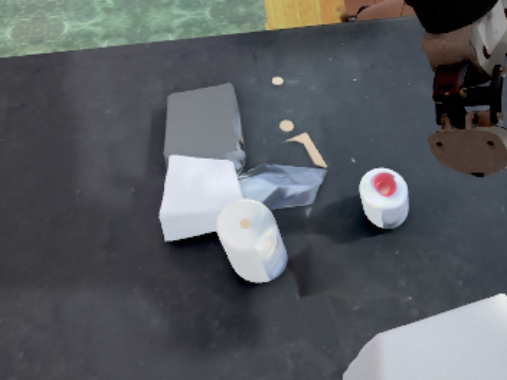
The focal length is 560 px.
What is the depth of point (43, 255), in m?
0.614
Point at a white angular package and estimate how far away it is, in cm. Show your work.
Position in the image: (182, 197)
Edge pixels: (198, 234), (206, 158)
Apparent span = √((206 - 198)² + (234 - 158)²) = 76 px
Physical span ≈ 8.5 cm
Depth = focal length × physical span / apparent span = 560 × 8.5 / 76 = 62.6 cm
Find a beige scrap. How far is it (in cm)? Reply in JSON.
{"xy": [304, 141], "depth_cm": 70.0}
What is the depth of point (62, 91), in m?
0.730
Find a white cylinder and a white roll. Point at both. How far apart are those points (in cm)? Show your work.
White cylinder: pixel (265, 246), depth ≈ 54.7 cm
White roll: pixel (376, 183), depth ≈ 60.6 cm
Offset across the image ≈ 13.6 cm
Depth offset = 60.6 - 54.7 = 5.9 cm
Distance = √(offset across the image² + depth offset²) = √(13.6² + 5.9²) = 14.8 cm
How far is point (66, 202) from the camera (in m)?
0.648
